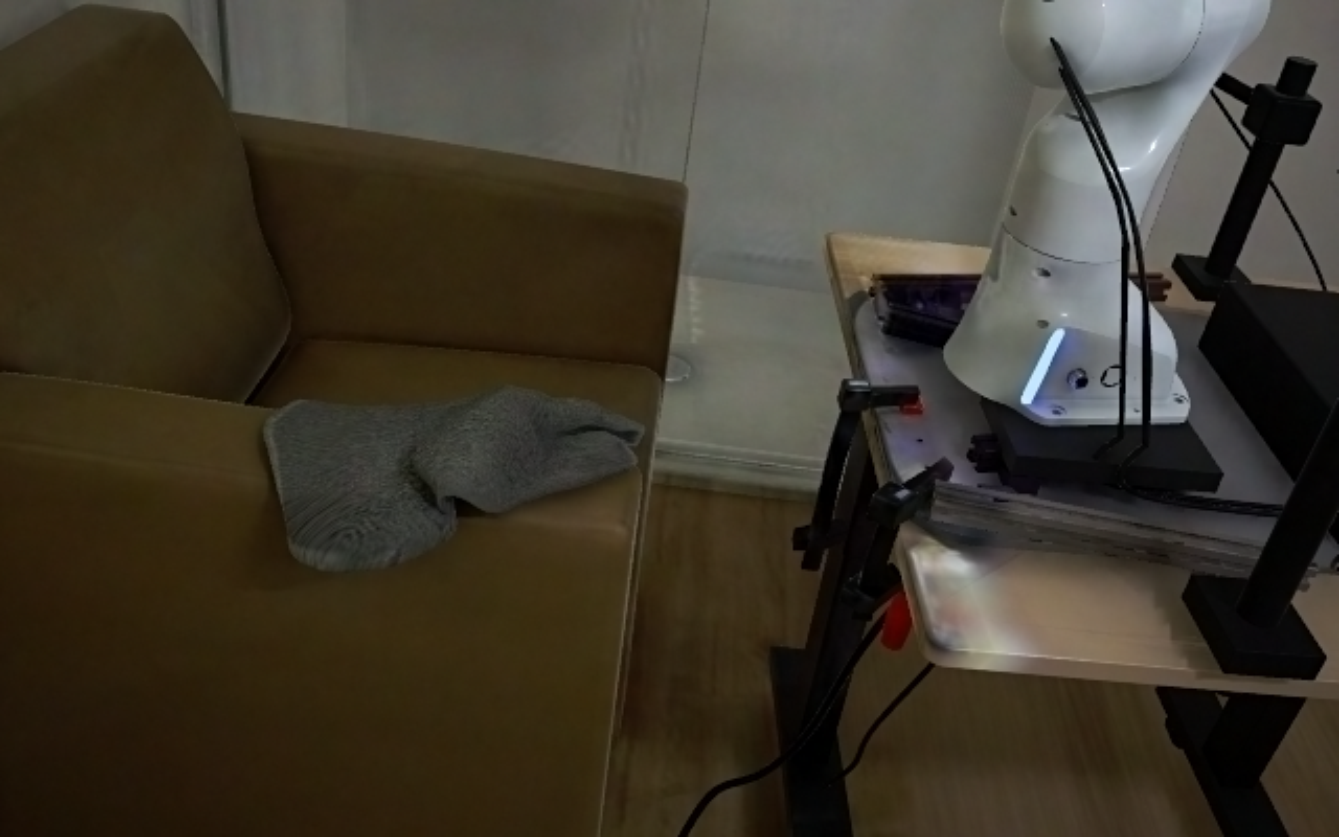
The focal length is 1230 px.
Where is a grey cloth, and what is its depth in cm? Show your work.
Position in the image: (367, 501)
Endpoints: (278, 489), (635, 464)
Span in the image = sqrt((635 - 278)**2 + (489 - 464)**2) = 358 px
Actual span ~ 29.9 cm
Depth = focal length * actual span / span in the image = 1230 * 29.9 / 358 = 102.7 cm
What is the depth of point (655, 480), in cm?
228.8
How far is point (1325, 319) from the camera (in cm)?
122.4
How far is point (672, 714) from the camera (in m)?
1.814
